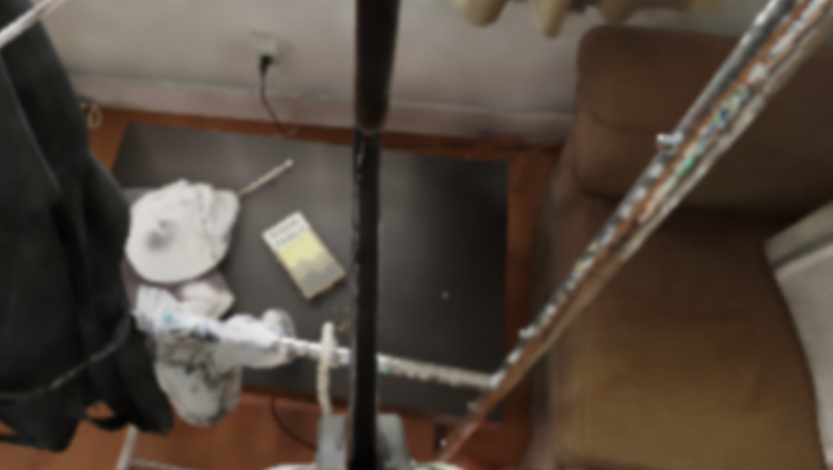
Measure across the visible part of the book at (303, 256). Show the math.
Actual span: about 17.5 cm
Endpoints: (281, 224), (327, 289)
Span in pixels = sqrt((327 - 281)^2 + (289 - 224)^2) = 80 px
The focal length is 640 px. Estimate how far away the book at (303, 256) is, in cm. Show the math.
Distance from the camera = focal length * actual span / span in pixels = 640 * 17.5 / 80 = 140.0 cm
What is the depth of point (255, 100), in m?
2.005
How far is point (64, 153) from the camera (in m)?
0.650
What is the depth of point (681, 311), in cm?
127.2
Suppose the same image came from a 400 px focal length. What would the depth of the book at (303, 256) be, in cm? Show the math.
Distance from the camera = focal length * actual span / span in pixels = 400 * 17.5 / 80 = 87.5 cm
